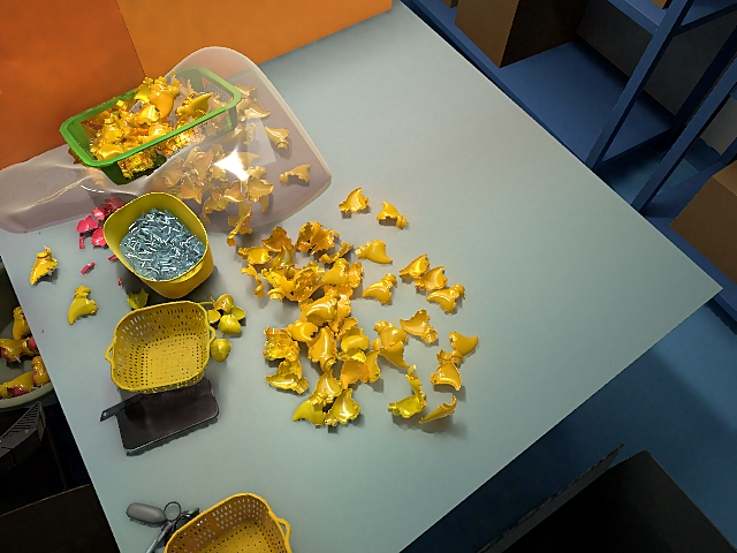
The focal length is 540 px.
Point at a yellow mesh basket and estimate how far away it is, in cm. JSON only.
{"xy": [160, 365], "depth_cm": 100.9}
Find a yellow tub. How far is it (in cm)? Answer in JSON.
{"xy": [118, 219], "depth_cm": 108.3}
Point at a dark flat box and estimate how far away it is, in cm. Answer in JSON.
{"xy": [165, 408], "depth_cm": 96.5}
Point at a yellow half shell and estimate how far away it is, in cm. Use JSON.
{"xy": [47, 267], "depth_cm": 108.4}
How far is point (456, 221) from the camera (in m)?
1.208
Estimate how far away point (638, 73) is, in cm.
170.6
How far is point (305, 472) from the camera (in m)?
0.929
